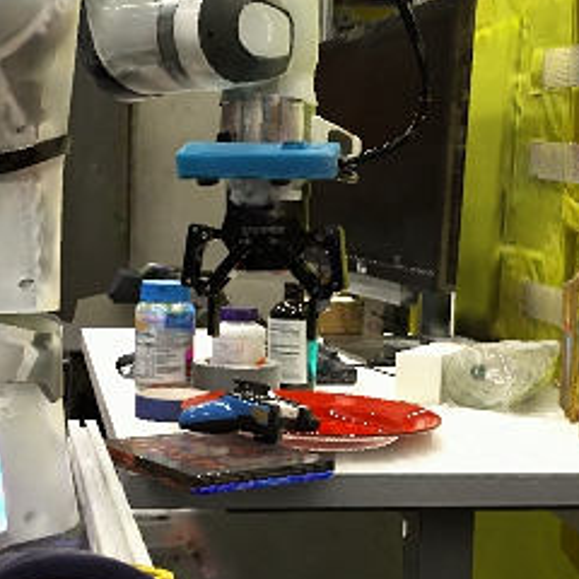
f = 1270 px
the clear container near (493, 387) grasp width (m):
0.08
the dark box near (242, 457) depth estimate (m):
1.07
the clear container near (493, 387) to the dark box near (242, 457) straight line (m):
0.46
